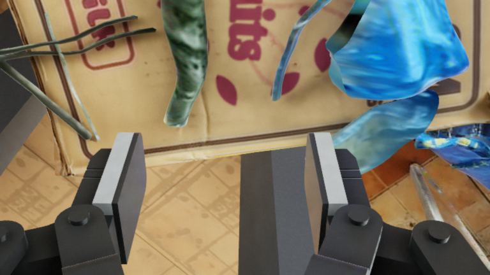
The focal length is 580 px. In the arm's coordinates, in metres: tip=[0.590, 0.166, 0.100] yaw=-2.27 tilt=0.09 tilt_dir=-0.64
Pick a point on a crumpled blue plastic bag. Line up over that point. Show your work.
Crumpled blue plastic bag: pixel (385, 55)
Spot straight below the gripper: (234, 21)
Offset right in the picture ≈ 0.075 m
Offset up in the picture ≈ -0.006 m
Picture right, in the arm's axes = (cos(yaw), sin(yaw)) = (cos(-2.27), sin(-2.27)) = (-0.644, -0.765)
Picture up, in the arm's axes = (-sin(yaw), cos(yaw)) = (0.765, -0.644)
Move = offset right × picture right + offset up × picture up = 0.075 × (-0.644, -0.765) + (-0.006) × (0.765, -0.644) = (-0.053, -0.054) m
Goal = tip + move = (0.590, 0.166) + (-0.053, -0.054) = (0.537, 0.112) m
Length of the move = √((-0.053)² + (-0.054)²) = 0.076 m
Lined up before the move (within 0.02 m)? 0.076 ≥ 0.02, so no
